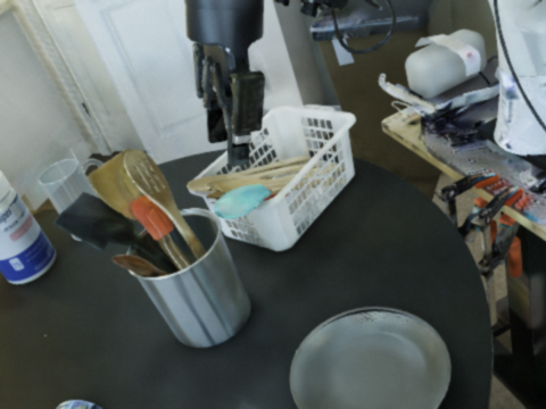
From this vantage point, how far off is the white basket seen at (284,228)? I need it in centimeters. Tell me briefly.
Approximately 97.6 cm.

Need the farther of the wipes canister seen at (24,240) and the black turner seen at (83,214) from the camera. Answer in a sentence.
The wipes canister is further.

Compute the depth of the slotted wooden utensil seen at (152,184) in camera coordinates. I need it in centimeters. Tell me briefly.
Close to 87.3 cm.

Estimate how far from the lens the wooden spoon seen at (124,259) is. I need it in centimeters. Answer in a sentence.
The depth is 78.1 cm.

